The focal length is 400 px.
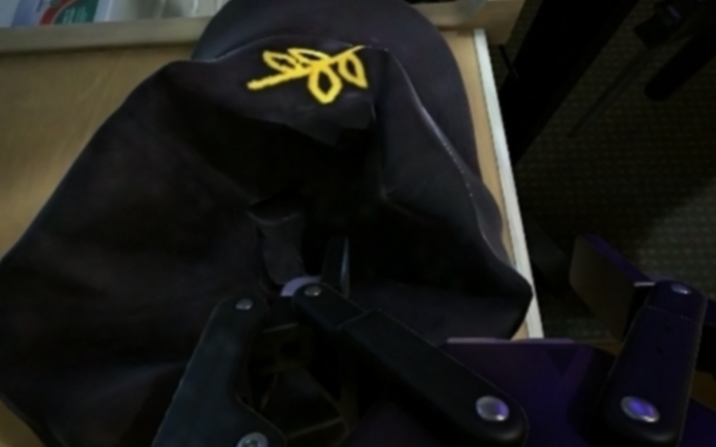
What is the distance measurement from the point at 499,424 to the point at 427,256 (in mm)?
108

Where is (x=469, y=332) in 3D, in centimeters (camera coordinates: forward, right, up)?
(14.5, 4.1, -4.0)

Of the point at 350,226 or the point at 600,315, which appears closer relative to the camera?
the point at 600,315

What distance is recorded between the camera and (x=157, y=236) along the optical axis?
0.167 m

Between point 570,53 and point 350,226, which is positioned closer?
point 350,226

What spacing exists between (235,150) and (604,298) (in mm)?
151

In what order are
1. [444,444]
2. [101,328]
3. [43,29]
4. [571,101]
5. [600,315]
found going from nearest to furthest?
[444,444]
[600,315]
[101,328]
[43,29]
[571,101]

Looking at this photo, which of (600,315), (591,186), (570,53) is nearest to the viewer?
(600,315)

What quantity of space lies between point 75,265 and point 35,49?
0.183 metres

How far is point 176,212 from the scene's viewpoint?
16.7 cm

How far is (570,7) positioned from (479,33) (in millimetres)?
285

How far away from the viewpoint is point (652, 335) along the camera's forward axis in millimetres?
83

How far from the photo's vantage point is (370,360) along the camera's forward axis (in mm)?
84

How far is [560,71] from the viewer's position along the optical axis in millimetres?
504

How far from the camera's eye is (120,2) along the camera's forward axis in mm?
389

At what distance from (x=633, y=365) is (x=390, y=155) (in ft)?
0.334

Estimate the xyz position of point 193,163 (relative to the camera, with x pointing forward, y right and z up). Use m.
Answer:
(0.168, -0.069, 0.025)

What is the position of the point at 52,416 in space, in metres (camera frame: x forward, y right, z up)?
(0.136, -0.103, -0.065)

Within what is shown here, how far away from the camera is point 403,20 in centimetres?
22.4

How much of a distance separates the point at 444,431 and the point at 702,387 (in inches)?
10.85

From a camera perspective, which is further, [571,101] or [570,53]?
[571,101]

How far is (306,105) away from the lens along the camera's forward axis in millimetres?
162

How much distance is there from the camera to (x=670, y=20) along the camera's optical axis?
0.257 metres
